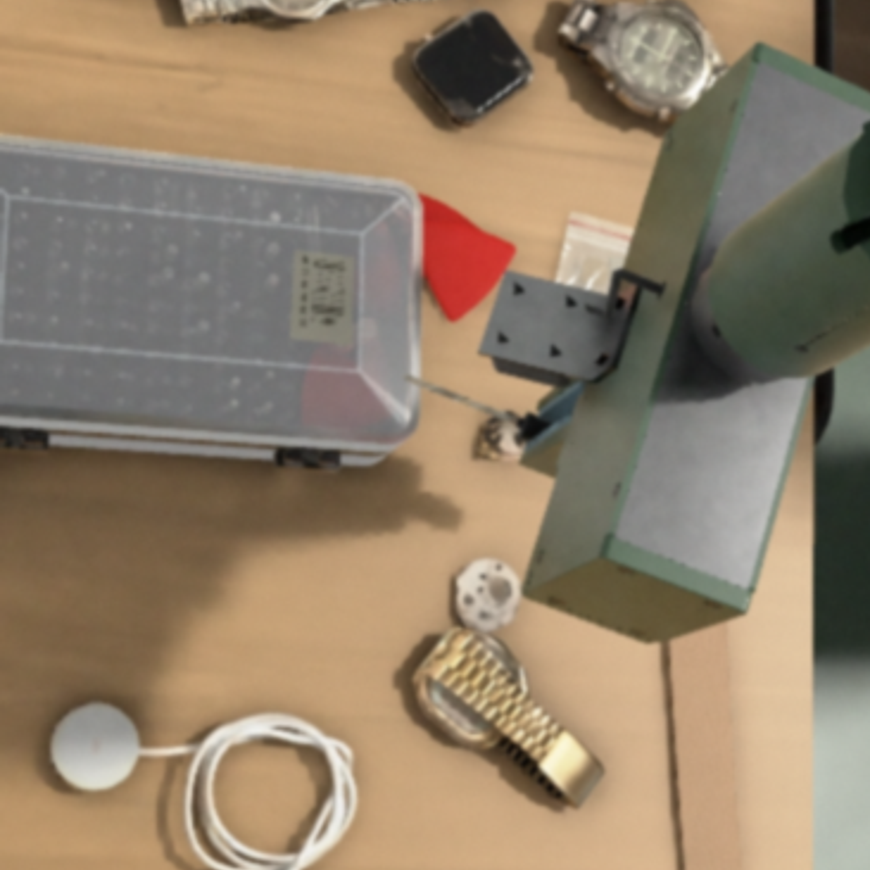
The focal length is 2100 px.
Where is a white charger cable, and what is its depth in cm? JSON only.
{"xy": [77, 757], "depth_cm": 68.9}
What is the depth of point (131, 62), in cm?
74.8
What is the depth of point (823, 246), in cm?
47.5
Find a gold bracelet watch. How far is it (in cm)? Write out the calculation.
Pixel: (483, 711)
Edges: (429, 653), (598, 780)
Span in the image = sqrt((598 - 429)**2 + (780 - 653)**2) = 211 px
Physical span ~ 7.6 cm
Depth = focal length * physical span / span in the image = 2100 * 7.6 / 211 = 75.6 cm
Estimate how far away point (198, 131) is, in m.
0.752
